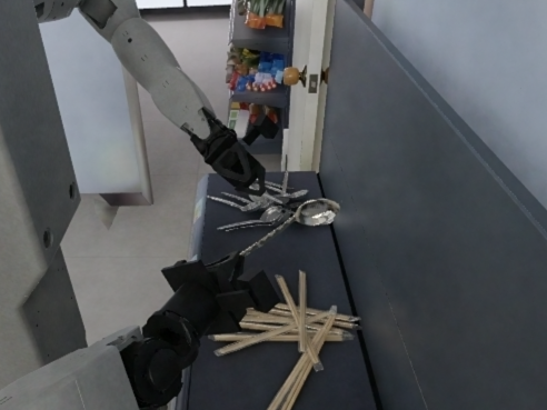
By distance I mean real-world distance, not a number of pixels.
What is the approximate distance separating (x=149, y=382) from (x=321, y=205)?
33.5 cm

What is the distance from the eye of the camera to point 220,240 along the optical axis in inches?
43.13

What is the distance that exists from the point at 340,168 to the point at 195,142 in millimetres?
328

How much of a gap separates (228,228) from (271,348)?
36.6cm

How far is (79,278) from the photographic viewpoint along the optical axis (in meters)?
2.161

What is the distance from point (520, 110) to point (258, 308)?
368mm

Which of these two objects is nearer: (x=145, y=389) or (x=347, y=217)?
(x=145, y=389)

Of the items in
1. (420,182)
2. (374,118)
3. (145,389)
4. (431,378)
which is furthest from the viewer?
(374,118)

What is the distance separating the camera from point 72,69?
2208 mm

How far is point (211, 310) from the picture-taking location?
0.530 metres

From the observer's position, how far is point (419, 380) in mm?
620

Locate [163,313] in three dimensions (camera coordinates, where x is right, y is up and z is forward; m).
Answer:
(-0.121, -0.119, 0.496)

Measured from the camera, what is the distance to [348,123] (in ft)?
3.301

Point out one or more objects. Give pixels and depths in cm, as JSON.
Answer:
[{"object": "silver spoon", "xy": [319, 213], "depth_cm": 66.8}]

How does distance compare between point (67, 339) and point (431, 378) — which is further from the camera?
point (67, 339)

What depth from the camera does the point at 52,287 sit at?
0.767m

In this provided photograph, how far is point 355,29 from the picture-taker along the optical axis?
0.949 metres

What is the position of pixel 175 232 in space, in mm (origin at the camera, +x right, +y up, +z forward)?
(-541, -153, 2487)
